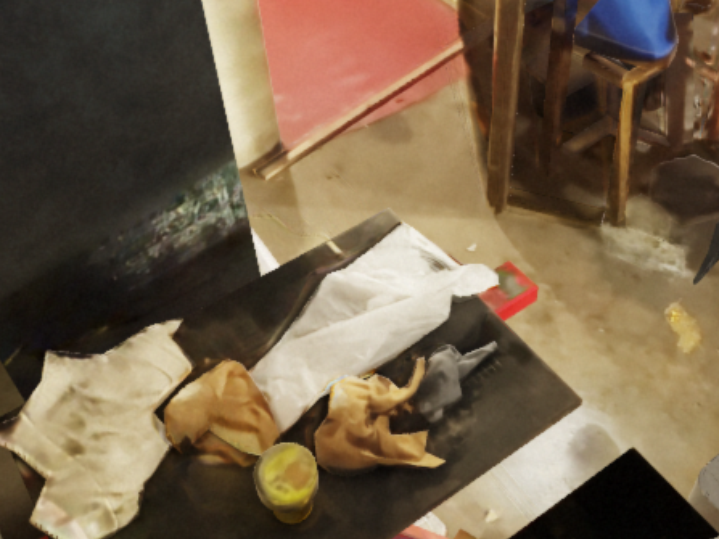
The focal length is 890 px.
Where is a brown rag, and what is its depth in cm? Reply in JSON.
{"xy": [237, 420], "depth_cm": 106.7}
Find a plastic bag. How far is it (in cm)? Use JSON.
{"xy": [391, 317], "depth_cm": 115.0}
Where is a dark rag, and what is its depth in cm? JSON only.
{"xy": [454, 372], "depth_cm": 109.3}
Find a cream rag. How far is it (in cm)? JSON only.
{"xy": [69, 427], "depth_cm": 106.1}
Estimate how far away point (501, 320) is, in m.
1.167
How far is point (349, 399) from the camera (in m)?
1.047
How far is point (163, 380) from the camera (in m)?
1.106
